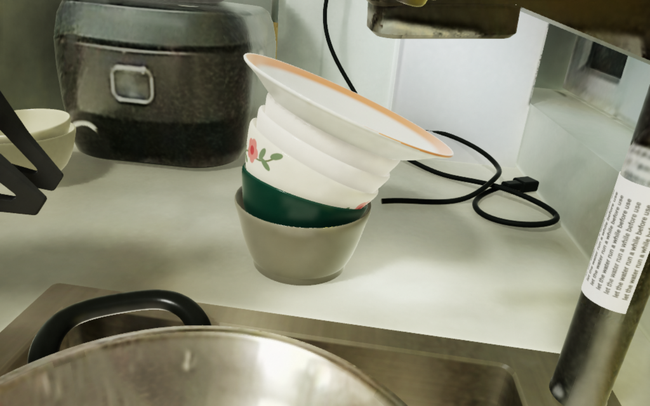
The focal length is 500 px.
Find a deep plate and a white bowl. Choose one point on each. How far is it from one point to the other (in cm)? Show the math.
Deep plate: at (348, 114), depth ≈ 50.8 cm
White bowl: at (333, 170), depth ≈ 39.3 cm
Offset in the image plane ≈ 6.6 cm
Depth offset = 50.8 − 39.3 = 11.5 cm
Total distance = √(offset in the image plane² + depth offset²) = √(6.6² + 11.5²) = 13.3 cm
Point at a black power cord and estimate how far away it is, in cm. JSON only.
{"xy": [529, 224], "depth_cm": 58.9}
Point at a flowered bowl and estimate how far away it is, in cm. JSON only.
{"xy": [315, 184], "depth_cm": 39.6}
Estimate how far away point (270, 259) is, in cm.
43.6
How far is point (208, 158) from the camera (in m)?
0.676
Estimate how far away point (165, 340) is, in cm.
34.1
